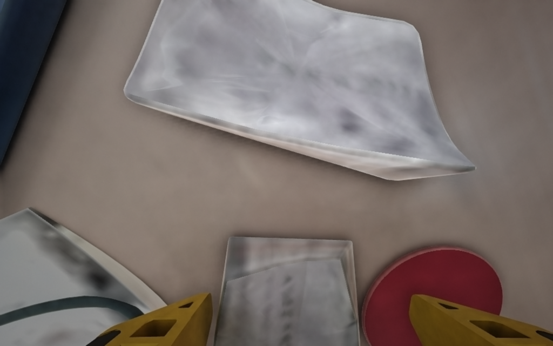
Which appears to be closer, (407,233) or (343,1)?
(343,1)

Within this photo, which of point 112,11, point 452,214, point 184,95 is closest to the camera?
point 184,95

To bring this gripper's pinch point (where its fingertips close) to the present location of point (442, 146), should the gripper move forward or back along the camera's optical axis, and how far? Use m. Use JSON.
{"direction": "back", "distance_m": 0.026}

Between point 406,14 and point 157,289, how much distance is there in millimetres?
191

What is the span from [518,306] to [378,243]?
0.108 metres

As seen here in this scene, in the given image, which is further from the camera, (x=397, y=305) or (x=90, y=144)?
(x=397, y=305)

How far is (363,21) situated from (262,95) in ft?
0.146

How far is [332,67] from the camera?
0.225 ft

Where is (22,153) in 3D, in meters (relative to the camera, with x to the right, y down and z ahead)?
(-0.123, -0.010, 0.090)

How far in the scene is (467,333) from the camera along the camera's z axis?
0.201ft

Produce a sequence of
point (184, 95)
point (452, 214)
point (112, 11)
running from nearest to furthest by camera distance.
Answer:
point (184, 95) < point (112, 11) < point (452, 214)

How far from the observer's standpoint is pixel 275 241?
0.326 feet

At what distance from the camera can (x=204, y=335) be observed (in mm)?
79

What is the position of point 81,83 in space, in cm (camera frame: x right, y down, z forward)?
(-9.0, -4.1, 8.5)

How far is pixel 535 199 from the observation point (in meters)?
0.106

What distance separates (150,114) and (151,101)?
0.115ft

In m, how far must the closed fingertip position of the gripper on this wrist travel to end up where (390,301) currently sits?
0.057

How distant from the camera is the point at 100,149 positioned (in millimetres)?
91

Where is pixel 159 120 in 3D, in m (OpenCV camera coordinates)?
(-0.057, -0.025, 0.090)

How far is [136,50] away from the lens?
0.274 ft

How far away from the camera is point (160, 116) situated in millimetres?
89

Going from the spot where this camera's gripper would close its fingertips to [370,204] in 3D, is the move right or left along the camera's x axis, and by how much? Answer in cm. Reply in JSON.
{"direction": "right", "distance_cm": 3.6}

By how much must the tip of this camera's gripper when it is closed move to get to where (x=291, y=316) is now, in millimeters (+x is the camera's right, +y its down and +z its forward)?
(-9, 7, 3)

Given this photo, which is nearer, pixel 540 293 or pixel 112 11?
pixel 112 11

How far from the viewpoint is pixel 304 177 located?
0.321 ft

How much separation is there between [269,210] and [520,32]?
15.0 cm
